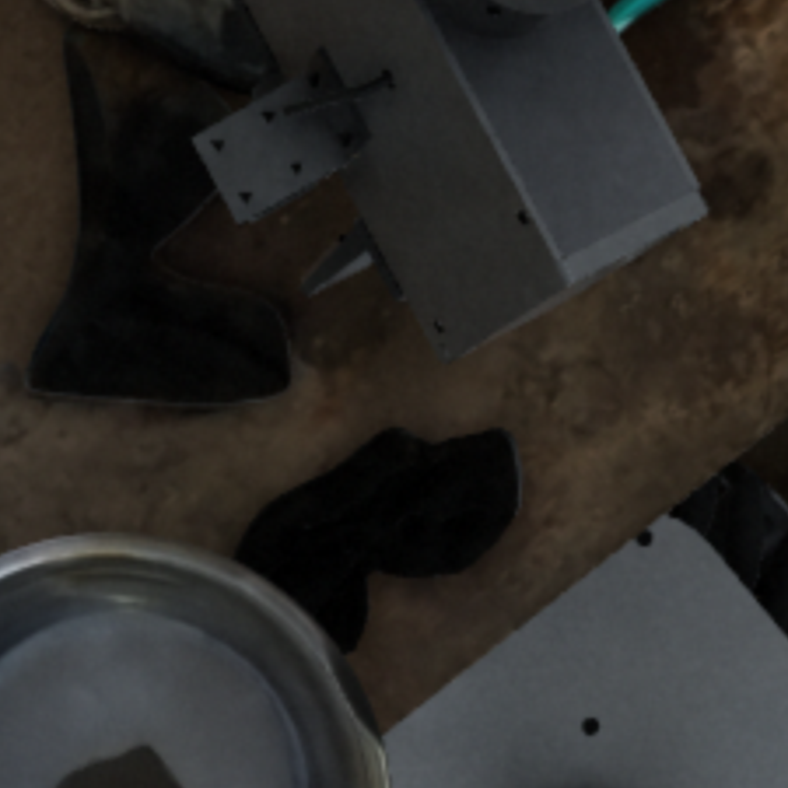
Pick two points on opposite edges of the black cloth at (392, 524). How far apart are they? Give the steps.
Physical size ≈ 5.8 cm
Edges: (345, 459), (431, 577)
Size in pixels = sqrt((431 - 345)^2 + (577 - 459)^2) = 146 px
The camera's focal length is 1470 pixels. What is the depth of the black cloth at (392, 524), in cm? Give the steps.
Depth = focal length * physical size / size in pixels = 1470 * 5.8 / 146 = 58.4 cm
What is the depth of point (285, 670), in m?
0.519
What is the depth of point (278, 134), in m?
0.401
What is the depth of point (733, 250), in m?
0.597
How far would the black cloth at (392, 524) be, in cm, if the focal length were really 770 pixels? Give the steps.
Depth = focal length * physical size / size in pixels = 770 * 5.8 / 146 = 30.6 cm
